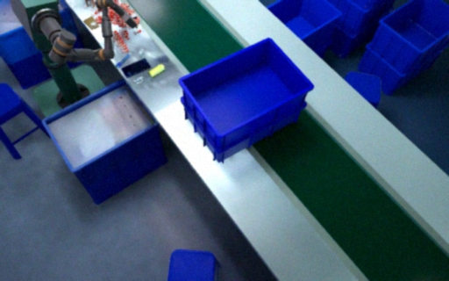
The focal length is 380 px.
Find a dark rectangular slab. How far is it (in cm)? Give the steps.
Location: (135, 67)
Edges: (123, 73), (148, 63)
Size in the image = √((148 - 123)² + (73 - 63)²) = 27 px
Actual size ≈ 17.1 cm
Distance from the camera = focal length · actual size / size in the image = 380 · 17.1 / 27 = 240.7 cm
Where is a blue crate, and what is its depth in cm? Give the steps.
Location: (267, 77)
Edges: (192, 125), (298, 67)
Size in the image = √((298 - 192)² + (125 - 67)²) = 121 px
Actual size ≈ 65.9 cm
Distance from the camera = focal length · actual size / size in the image = 380 · 65.9 / 121 = 207.0 cm
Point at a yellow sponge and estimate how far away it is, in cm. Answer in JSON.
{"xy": [159, 70], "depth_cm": 247.7}
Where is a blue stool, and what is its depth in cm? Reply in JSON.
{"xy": [15, 102], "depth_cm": 268.3}
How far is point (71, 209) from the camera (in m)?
2.793
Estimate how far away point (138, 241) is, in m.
2.696
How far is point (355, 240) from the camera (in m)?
1.998
